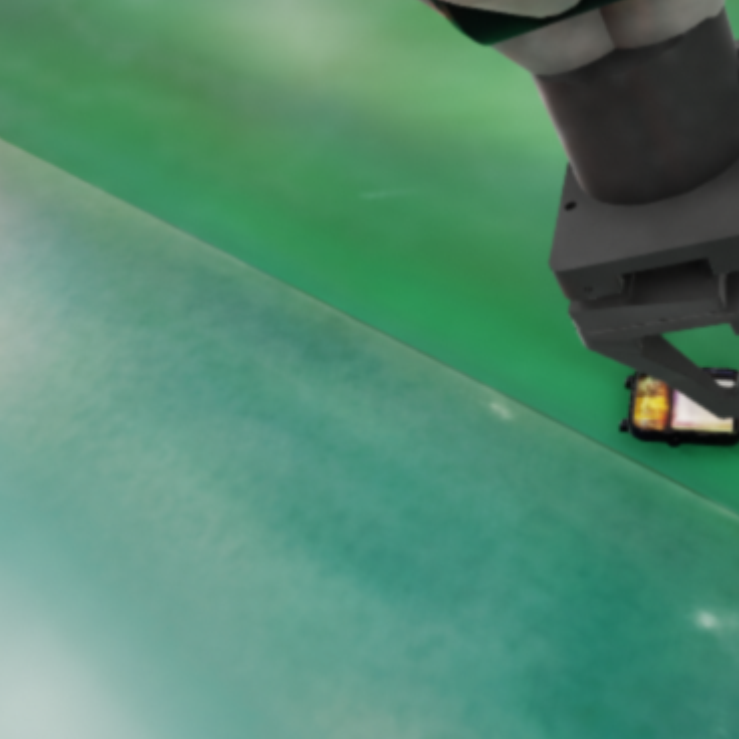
Q1. does the camera sit more than 70 cm from the spot at (709, 380)
[a] Yes
[b] No
A1. b

Q2. I'd like to know which is nearer the camera: the spot at (719, 406) or the spot at (711, 209).
[a] the spot at (711, 209)
[b] the spot at (719, 406)
A2. a

Q3. Depth-wise, which is further back, the spot at (735, 408) or the spot at (707, 57)?
[a] the spot at (735, 408)
[b] the spot at (707, 57)
A3. a

Q4. Depth reading at the spot at (637, 364)?
[a] 64.9 cm
[b] 31.2 cm
[c] 15.0 cm
[d] 7.2 cm
A4. b

Q5. Depth to the spot at (557, 229), please.
[a] 17.4 cm
[b] 29.4 cm
A5. b

